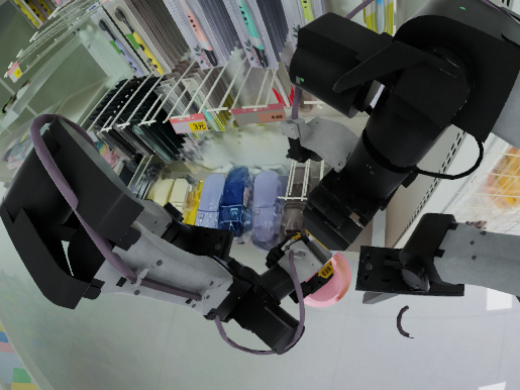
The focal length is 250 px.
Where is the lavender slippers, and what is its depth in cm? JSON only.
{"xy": [270, 222], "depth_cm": 90.3}
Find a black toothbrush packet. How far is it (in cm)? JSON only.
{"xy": [154, 140], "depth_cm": 60.2}
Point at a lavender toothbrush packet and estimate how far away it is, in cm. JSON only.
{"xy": [133, 60], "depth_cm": 45.3}
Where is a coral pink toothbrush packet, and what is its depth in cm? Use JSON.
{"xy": [183, 1], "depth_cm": 27.4}
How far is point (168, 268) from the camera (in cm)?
18.5
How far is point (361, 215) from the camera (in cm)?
20.9
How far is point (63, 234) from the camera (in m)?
0.162
